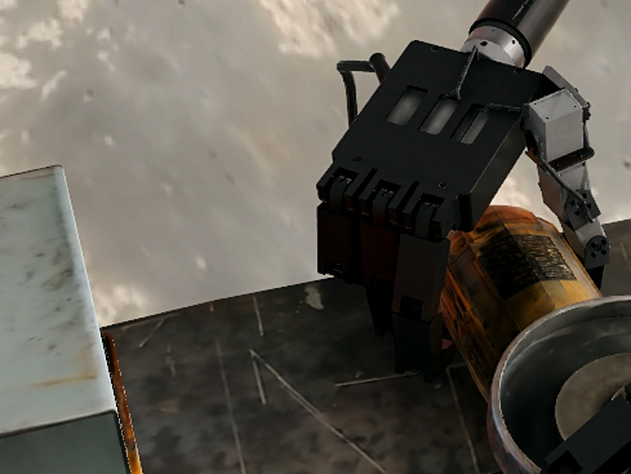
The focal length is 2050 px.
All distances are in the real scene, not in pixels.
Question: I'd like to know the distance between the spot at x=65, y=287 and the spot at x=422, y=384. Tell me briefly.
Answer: ~0.39 m

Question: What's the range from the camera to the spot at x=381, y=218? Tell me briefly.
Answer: Roughly 1.39 m.

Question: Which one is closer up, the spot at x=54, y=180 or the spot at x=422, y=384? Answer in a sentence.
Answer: It looks like the spot at x=54, y=180 is nearer.

